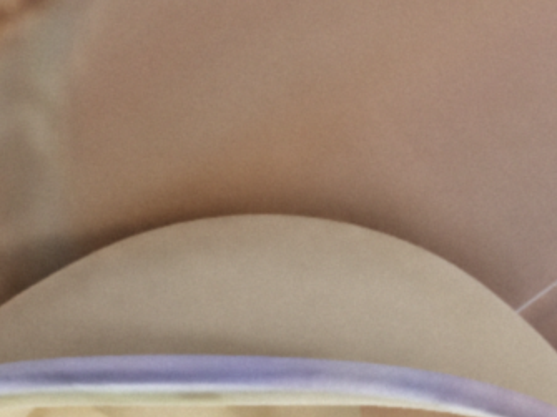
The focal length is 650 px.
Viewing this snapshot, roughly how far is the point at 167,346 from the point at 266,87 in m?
0.060

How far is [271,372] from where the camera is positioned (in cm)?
6.1

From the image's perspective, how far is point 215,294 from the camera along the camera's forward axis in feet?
0.275

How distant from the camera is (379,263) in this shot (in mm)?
94

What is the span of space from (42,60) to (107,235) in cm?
3.6

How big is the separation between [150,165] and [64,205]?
0.75 inches

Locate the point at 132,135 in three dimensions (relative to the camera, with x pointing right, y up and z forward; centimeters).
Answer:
(-2.8, 1.4, 12.0)

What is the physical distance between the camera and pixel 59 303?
0.285ft

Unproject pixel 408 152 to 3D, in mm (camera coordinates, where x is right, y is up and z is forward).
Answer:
(25, 11, 123)

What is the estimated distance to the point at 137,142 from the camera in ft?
0.395

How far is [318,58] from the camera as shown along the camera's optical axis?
0.119 m

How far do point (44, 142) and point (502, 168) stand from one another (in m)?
0.090

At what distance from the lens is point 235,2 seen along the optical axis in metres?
0.117

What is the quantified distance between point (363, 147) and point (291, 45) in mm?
23

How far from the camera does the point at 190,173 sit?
12.2cm

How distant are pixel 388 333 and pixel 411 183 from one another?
0.050 metres

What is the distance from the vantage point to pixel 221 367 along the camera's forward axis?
0.201ft

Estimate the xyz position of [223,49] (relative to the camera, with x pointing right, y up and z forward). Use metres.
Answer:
(-0.010, 0.030, 0.118)
